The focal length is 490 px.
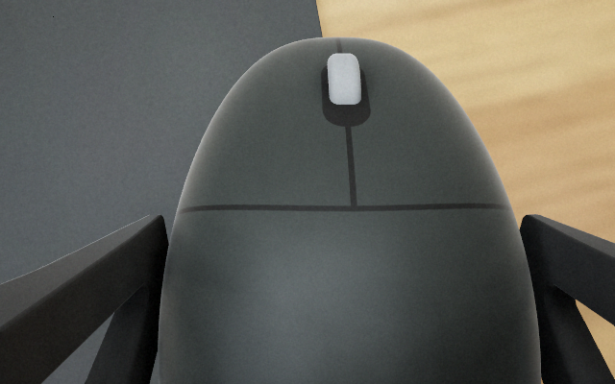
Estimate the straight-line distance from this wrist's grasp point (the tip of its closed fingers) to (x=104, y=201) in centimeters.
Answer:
11.5

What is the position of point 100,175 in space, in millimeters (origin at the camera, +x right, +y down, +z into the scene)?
(-78, -6, 185)

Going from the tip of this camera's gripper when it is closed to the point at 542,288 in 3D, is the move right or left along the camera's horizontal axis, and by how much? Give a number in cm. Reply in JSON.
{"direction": "right", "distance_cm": 3.6}

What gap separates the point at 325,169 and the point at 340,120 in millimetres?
12

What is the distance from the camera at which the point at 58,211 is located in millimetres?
181

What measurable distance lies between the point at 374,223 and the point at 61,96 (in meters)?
0.165

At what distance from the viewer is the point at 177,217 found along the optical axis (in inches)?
3.68

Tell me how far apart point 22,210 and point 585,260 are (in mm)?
182

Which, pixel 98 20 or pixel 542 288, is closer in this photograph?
pixel 542 288

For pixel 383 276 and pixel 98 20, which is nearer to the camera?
pixel 383 276

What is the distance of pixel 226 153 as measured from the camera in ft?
0.292

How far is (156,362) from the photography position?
0.167 m

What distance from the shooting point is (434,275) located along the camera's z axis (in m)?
0.072

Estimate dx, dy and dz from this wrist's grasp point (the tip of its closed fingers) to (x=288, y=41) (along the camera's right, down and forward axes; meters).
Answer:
(-0.015, -0.071, 0.096)

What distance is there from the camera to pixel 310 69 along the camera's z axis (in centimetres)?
10.1

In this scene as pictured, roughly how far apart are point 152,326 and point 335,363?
0.134 feet

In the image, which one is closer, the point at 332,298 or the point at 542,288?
the point at 332,298

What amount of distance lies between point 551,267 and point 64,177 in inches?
6.58

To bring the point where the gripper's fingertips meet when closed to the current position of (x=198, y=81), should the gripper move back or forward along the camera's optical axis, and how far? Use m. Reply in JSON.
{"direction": "forward", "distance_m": 0.092}

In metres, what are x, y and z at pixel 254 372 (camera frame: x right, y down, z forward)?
(-0.008, 0.025, 0.069)

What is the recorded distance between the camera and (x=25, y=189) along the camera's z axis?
7.23 inches

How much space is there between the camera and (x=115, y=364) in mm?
84

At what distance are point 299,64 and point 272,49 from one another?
0.100 meters

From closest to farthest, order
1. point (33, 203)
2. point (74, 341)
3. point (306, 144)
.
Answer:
point (74, 341) < point (306, 144) < point (33, 203)

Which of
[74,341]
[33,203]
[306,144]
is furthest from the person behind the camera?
[33,203]

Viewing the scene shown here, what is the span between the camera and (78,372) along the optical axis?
0.166m

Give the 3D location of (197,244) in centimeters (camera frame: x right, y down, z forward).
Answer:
(-1.8, 0.9, 8.1)
